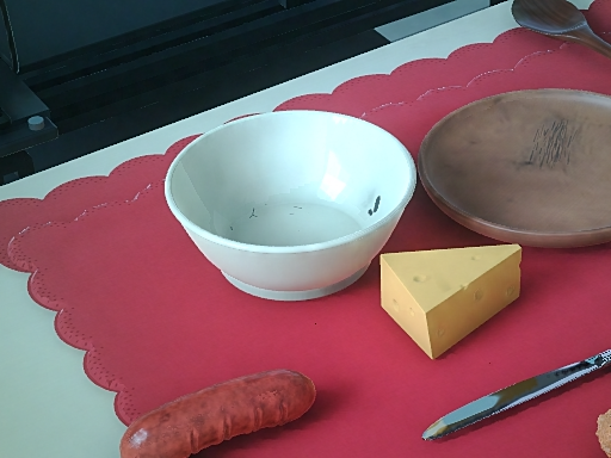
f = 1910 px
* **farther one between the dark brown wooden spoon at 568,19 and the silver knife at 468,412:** The dark brown wooden spoon
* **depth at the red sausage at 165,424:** 866 mm
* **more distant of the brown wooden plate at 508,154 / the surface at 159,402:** The brown wooden plate at 508,154
